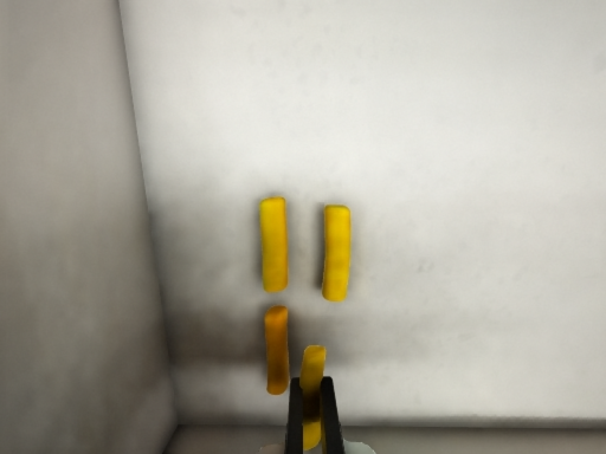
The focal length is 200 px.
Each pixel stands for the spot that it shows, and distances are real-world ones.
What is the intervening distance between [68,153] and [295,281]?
0.113 metres

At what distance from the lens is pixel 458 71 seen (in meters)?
0.099

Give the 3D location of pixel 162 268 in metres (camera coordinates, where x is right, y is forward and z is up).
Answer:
(-0.084, 0.119, -0.025)

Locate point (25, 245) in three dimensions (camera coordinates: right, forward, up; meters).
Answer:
(-0.089, 0.064, -0.006)

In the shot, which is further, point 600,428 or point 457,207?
point 600,428

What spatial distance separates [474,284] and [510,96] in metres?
0.101

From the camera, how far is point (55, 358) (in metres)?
0.071

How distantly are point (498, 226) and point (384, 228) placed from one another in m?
0.064

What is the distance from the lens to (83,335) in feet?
0.263

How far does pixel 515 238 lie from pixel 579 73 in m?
0.084

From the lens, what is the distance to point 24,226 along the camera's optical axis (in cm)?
6.4

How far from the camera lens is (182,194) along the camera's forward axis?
111 mm

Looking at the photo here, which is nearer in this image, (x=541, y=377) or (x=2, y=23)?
(x=2, y=23)

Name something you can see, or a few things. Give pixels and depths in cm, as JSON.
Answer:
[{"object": "yellow toy fry", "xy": [276, 383], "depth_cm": 11.7}]

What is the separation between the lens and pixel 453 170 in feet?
0.351

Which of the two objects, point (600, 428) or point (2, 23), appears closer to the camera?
point (2, 23)

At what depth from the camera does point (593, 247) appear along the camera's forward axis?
0.113 m

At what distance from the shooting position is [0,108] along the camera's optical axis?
5.9 centimetres
